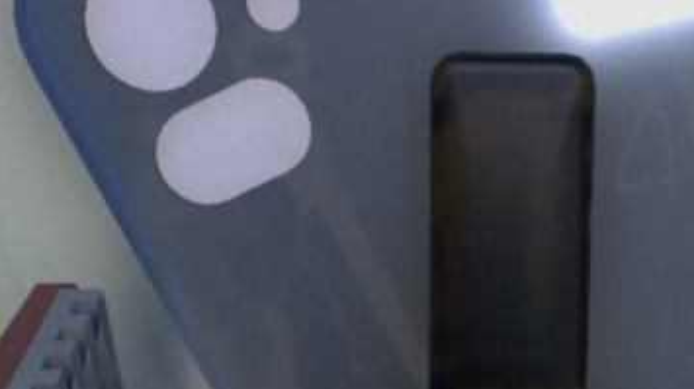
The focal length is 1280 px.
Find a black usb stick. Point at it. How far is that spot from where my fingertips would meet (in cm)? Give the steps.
Where the fingertips would meet: pixel (475, 366), depth ≈ 12.7 cm
Black usb stick: pixel (522, 350), depth ≈ 14.4 cm
Ahead = object depth - fingertip depth = 14.4 - 12.7 = 1.7 cm
Right of the fingertips ≈ 0.5 cm
Down from the fingertips ≈ 0.1 cm
Straight-line distance = √(ahead² + right² + down²) = √(1.7² + 0.5² + 0.1²) = 1.8 cm
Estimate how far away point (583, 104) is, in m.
0.139
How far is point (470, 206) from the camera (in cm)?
14.1
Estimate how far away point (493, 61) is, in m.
0.138
